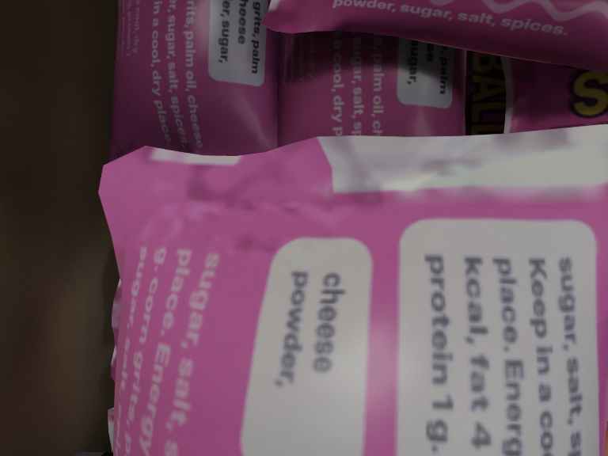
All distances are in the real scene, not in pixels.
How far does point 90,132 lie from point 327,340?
0.520 ft

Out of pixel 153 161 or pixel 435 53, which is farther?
pixel 435 53

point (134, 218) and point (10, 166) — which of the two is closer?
point (134, 218)

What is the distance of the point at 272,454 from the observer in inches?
1.92

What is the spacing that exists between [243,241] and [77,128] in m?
0.137

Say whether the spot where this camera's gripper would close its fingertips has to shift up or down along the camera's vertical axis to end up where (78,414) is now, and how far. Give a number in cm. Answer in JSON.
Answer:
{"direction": "down", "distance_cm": 2.4}

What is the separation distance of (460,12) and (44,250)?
150mm

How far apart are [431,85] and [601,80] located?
0.160ft

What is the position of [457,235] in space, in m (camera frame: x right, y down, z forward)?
(0.019, 0.001, 0.054)

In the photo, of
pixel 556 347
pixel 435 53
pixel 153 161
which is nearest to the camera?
pixel 556 347

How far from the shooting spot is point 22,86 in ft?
0.467

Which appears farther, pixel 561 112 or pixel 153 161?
pixel 561 112

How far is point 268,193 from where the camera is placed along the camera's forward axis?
64mm

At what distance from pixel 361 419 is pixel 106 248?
0.546 feet

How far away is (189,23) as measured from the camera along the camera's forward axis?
0.496 ft

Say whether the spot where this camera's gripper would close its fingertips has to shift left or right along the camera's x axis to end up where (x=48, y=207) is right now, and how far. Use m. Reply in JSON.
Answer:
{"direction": "left", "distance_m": 0.089}

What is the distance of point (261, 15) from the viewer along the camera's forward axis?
6.09 inches

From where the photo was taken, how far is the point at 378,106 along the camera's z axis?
144 mm

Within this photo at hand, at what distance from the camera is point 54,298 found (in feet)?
0.526

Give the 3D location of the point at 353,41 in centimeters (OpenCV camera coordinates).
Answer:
(1.6, -6.0, 14.3)

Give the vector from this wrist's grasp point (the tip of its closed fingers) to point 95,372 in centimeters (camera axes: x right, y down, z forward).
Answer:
(-8.7, 1.0, 9.9)

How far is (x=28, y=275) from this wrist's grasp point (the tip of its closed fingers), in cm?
11.6

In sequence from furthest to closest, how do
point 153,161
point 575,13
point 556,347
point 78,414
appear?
1. point 78,414
2. point 575,13
3. point 153,161
4. point 556,347

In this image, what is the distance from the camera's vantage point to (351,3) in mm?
124

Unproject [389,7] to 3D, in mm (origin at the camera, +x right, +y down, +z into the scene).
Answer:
(23, -59, 120)

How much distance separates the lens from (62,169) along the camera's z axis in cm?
16.1

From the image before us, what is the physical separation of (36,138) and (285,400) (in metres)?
0.140
